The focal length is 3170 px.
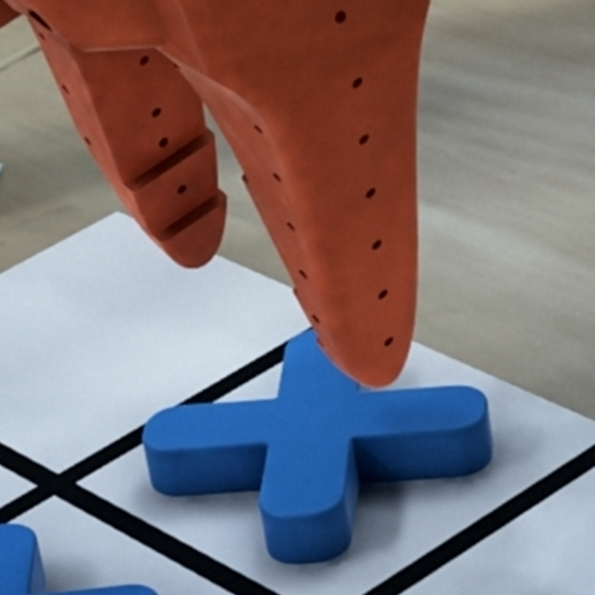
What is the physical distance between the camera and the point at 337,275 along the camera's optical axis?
1.235 feet

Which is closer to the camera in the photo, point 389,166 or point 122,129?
point 389,166

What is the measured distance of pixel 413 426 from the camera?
0.449 m

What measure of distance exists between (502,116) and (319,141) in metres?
0.200

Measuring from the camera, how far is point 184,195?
1.401 feet

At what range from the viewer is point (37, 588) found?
435 mm

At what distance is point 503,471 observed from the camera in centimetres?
45.2

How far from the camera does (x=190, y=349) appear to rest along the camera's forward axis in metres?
0.494

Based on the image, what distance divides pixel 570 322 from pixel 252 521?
6.8cm

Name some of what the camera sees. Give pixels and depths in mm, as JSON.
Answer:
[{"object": "blue cross", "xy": [313, 428], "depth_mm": 452}]

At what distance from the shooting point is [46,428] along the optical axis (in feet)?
1.573

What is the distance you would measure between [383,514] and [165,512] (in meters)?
0.032

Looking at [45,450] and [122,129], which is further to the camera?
[45,450]

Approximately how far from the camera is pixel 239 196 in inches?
21.30

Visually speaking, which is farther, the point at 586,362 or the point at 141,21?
the point at 586,362

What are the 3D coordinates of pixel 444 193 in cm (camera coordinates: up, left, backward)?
(1.7, -2.5, -53.1)

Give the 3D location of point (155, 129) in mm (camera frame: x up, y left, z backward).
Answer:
(22, 19, -418)

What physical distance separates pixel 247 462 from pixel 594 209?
9.4 centimetres
